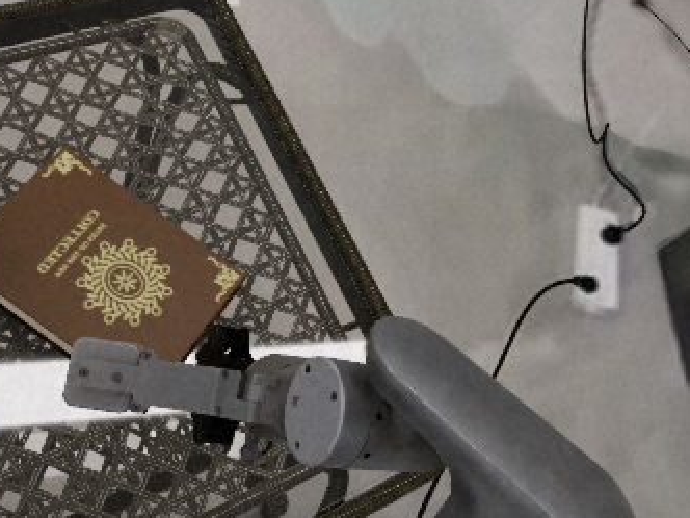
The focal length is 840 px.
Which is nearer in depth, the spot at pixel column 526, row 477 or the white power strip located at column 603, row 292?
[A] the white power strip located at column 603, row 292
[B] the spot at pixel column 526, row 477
[B]
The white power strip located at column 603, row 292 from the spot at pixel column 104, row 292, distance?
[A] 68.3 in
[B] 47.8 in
[B]
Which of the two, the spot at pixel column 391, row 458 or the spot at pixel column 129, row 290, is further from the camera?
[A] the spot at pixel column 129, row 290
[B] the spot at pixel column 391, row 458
[A]
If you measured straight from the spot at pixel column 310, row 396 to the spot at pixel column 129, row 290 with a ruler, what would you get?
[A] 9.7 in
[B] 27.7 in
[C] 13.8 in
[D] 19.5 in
[C]
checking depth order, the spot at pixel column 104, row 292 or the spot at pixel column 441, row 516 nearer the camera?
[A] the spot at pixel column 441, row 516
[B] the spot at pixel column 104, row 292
[A]
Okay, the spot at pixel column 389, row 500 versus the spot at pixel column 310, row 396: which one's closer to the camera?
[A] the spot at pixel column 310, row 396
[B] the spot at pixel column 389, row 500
[A]
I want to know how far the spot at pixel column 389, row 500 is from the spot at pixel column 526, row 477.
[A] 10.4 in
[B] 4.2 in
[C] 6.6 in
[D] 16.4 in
[D]
